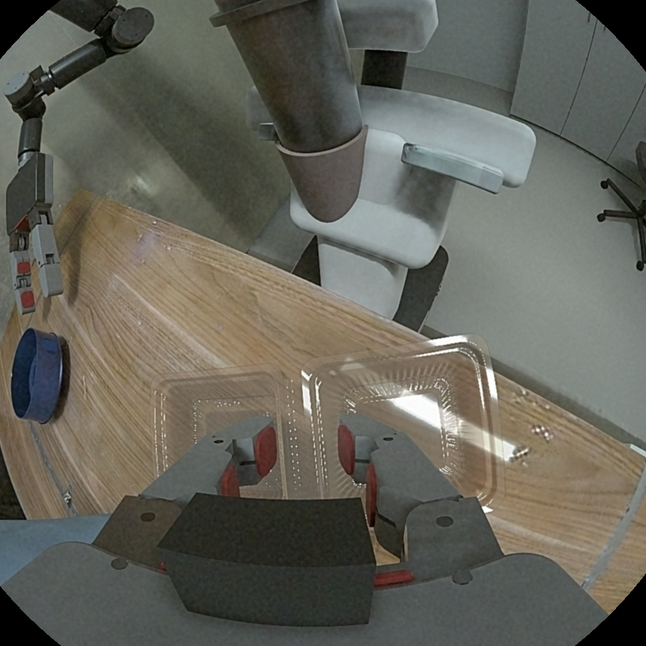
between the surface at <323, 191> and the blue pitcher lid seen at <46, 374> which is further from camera Probably the surface at <323, 191>.
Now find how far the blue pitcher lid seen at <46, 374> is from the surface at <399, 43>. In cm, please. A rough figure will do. Looks like 68 cm.
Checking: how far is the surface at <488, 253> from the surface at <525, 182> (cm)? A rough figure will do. 61 cm
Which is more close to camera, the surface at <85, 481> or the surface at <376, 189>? The surface at <85, 481> is closer.
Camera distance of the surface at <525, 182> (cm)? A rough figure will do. Depth: 118 cm.
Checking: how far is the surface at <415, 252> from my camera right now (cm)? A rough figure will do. I'd estimate 47 cm.
